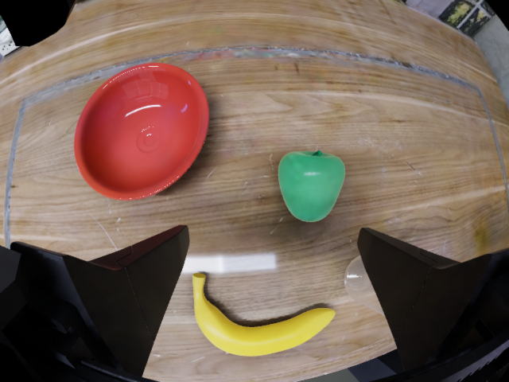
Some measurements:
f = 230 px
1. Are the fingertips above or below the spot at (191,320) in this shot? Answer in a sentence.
The fingertips appear above the spot at (191,320) in the shot.
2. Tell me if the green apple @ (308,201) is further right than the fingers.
Yes.
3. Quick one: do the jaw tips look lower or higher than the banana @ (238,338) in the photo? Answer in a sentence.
In the photo, the jaw tips appear higher than the banana @ (238,338).
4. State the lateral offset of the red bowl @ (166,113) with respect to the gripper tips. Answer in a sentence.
Relative to the jaws, the side-to-side position of the red bowl @ (166,113) is 12.4 cm to the left.
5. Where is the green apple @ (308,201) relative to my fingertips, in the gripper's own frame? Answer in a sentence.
The hand-frame displacement from the fingertips to the green apple @ (308,201) is 3.8 cm to the right, 1.9 cm down and 10.2 cm forward.
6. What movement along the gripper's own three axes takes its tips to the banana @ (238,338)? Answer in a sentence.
The gripper-frame move from the fingertips to the banana @ (238,338) is 2.8 cm to the left, 15.4 cm down and 5.1 cm forward.
